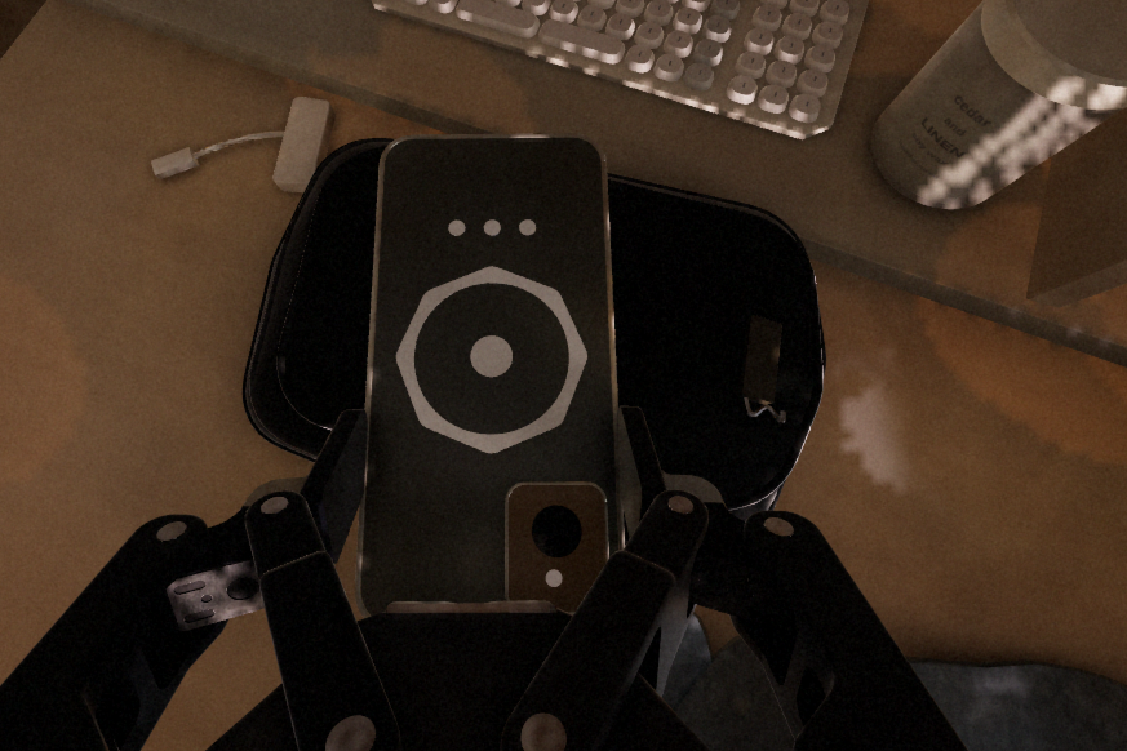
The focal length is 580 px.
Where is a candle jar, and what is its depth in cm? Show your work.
Pixel: (939, 115)
Edge pixels: (920, 69), (1031, 169)
Apparent size = sqrt((1031 - 920)**2 + (169 - 69)**2) = 149 px
True size ~ 6.5 cm
Depth = focal length * true size / apparent size = 580 * 6.5 / 149 = 25.3 cm
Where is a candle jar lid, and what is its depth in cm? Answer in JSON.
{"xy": [1050, 26], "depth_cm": 20.9}
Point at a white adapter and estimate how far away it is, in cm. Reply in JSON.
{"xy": [300, 137], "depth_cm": 32.7}
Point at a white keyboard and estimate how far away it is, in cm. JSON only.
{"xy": [766, 49], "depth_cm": 32.1}
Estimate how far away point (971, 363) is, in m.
0.291
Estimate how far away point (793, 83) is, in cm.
31.7
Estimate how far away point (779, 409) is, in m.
0.217
